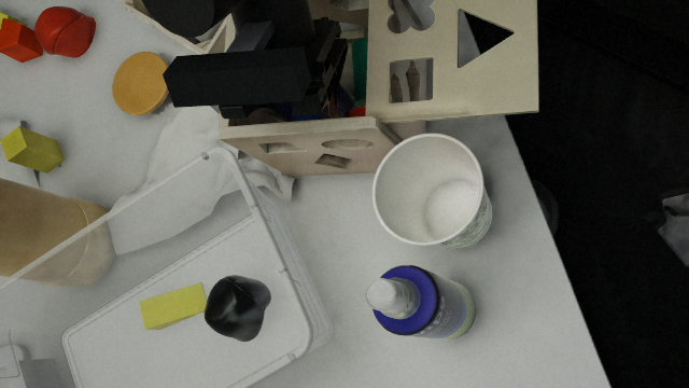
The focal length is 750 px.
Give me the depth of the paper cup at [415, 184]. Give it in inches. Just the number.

25.7

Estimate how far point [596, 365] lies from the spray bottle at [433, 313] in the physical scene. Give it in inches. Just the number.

6.8

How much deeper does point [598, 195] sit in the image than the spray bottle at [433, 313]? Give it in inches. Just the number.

30.8

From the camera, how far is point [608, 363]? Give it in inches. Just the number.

49.4

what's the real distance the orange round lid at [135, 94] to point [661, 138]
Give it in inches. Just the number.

35.8

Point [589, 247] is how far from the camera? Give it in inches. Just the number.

51.3

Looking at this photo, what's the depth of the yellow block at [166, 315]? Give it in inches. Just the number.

29.4

